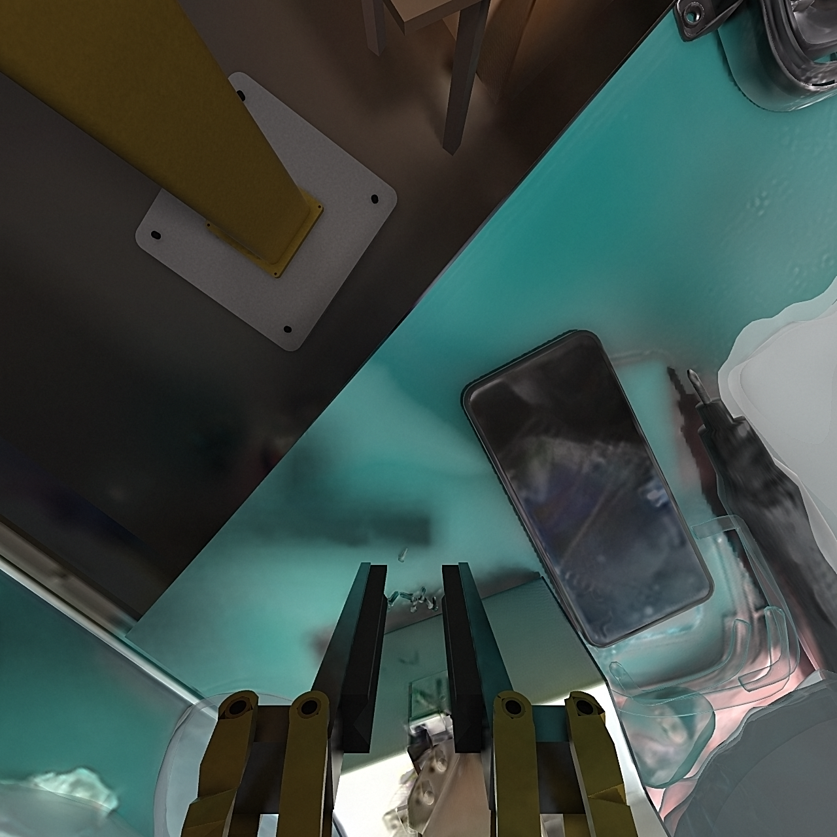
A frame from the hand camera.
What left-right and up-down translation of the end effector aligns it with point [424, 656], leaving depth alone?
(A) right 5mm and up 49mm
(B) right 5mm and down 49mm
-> (B)
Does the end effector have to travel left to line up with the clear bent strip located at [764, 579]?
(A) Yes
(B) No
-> (B)
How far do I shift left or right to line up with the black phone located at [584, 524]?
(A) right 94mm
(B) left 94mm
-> (A)
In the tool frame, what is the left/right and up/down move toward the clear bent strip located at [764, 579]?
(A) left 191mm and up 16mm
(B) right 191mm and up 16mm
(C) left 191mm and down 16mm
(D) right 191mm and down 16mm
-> (D)
